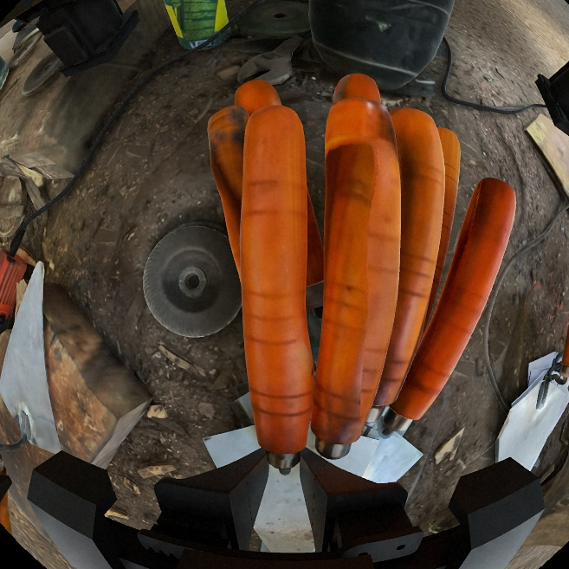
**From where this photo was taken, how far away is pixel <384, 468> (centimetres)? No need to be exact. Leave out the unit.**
18

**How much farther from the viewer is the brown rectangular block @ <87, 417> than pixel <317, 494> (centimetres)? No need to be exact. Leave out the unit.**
8

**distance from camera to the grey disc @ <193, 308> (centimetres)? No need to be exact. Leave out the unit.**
22

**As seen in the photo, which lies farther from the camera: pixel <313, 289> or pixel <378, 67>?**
pixel <378, 67>

